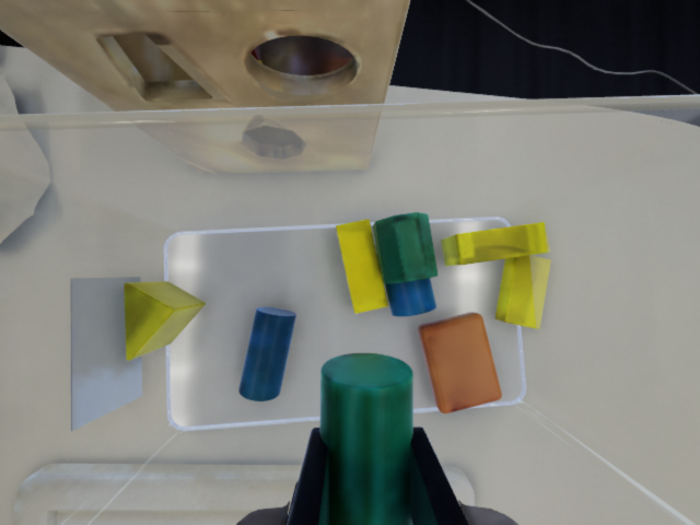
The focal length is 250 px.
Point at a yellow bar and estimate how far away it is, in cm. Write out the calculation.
Location: (372, 294)
Edge pixels: (351, 222), (371, 310)
Size in pixels = sqrt((371 - 351)^2 + (310 - 222)^2) = 90 px
Real size ≈ 6.5 cm
Distance from the camera = focal length * real size / size in pixels = 250 * 6.5 / 90 = 18.1 cm
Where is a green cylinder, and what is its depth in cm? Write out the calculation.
Location: (383, 431)
Edge pixels: (321, 439), (410, 439)
Size in pixels = 410 - 321 = 89 px
Real size ≈ 2.6 cm
Distance from the camera = focal length * real size / size in pixels = 250 * 2.6 / 89 = 7.3 cm
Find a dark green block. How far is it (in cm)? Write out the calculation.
Location: (416, 252)
Edge pixels: (399, 214), (410, 280)
Size in pixels = sqrt((410 - 399)^2 + (280 - 214)^2) = 67 px
Real size ≈ 4.5 cm
Distance from the camera = focal length * real size / size in pixels = 250 * 4.5 / 67 = 16.8 cm
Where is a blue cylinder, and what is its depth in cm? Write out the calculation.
Location: (269, 348)
Edge pixels: (247, 350), (287, 359)
Size in pixels = sqrt((287 - 247)^2 + (359 - 350)^2) = 41 px
Real size ≈ 2.9 cm
Distance from the camera = focal length * real size / size in pixels = 250 * 2.9 / 41 = 17.7 cm
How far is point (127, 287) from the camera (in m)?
0.158
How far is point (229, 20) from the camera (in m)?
0.084
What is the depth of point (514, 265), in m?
0.194
